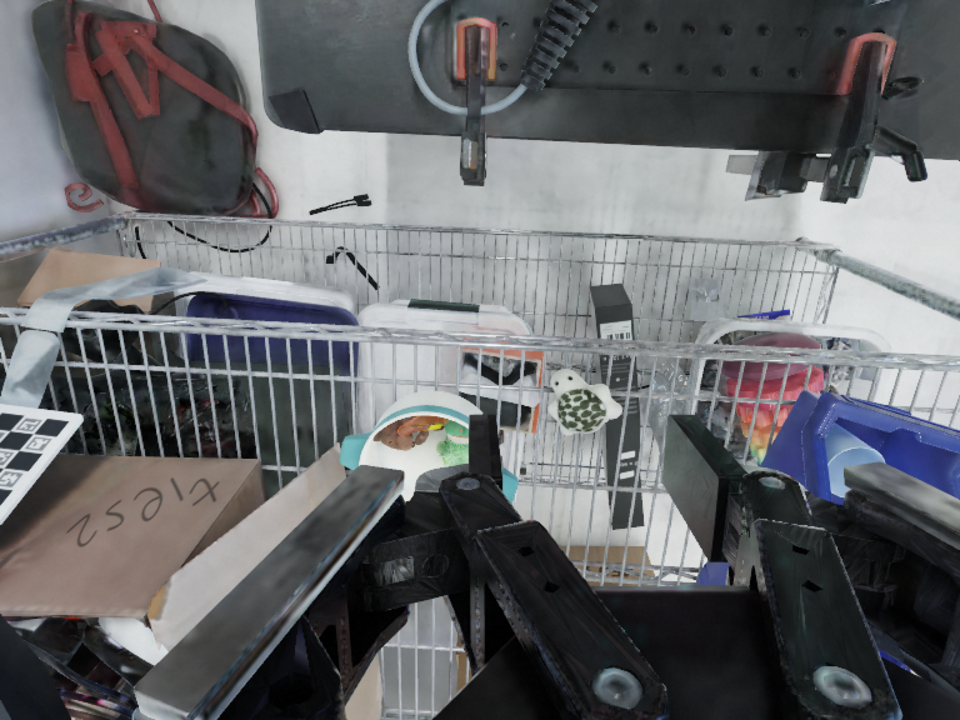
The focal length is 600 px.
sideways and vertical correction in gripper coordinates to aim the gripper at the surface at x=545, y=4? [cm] right 2 / up 18
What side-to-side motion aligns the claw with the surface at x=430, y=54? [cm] left 6
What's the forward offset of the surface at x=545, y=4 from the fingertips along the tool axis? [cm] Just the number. 31
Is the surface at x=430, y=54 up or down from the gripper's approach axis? up
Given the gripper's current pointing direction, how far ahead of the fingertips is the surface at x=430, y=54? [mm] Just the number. 327
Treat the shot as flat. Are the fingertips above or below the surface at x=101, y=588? Above.
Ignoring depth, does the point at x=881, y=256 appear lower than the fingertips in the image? No.
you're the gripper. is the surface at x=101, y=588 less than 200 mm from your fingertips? No.
